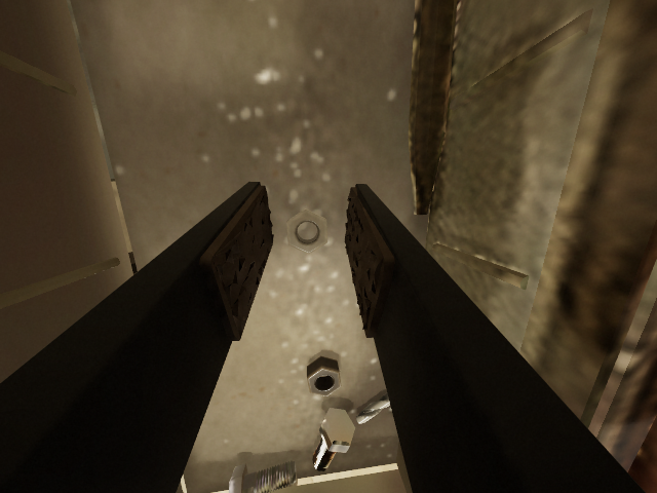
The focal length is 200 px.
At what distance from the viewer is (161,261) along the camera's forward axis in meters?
0.033

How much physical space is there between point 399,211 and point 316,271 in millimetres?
47

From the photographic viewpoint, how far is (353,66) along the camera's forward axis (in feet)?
0.247

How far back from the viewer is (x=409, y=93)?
0.080 metres

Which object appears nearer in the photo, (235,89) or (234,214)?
(234,214)

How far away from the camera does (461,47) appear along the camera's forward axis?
0.071 meters

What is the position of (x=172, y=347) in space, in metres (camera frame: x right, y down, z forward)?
(-0.022, 0.014, 0.029)

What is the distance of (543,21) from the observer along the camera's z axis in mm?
47

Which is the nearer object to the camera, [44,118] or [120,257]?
[44,118]

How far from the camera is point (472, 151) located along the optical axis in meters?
0.068

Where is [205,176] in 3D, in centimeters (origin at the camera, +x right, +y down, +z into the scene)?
(-4.8, -2.7, 7.9)

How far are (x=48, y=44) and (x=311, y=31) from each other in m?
0.076

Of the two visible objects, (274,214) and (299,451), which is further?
(299,451)

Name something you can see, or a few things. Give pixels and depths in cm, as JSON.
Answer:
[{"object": "steel bolt", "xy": [265, 479], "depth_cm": 10.9}]

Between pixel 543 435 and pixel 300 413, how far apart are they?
128mm

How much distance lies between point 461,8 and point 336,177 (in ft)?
0.231

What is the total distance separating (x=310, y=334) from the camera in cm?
10.1

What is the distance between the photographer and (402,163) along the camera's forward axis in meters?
0.086
